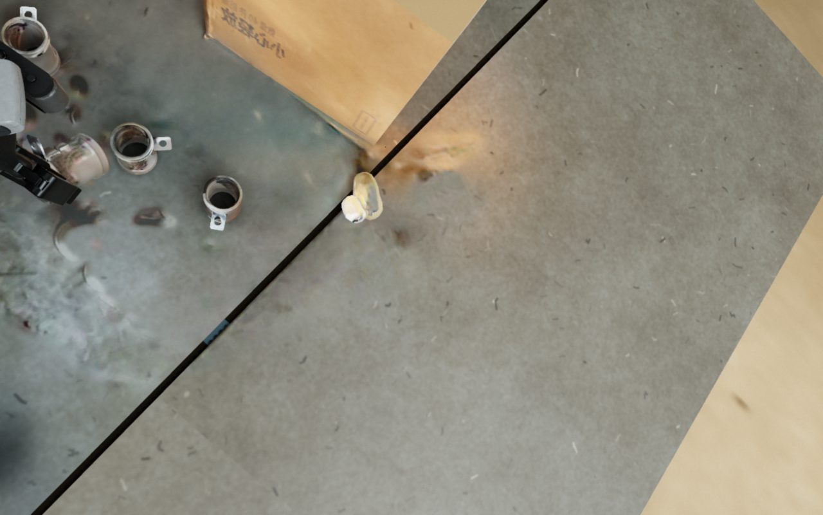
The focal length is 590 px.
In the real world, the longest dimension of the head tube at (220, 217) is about 82 mm.
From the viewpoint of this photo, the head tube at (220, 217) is 894 mm away.
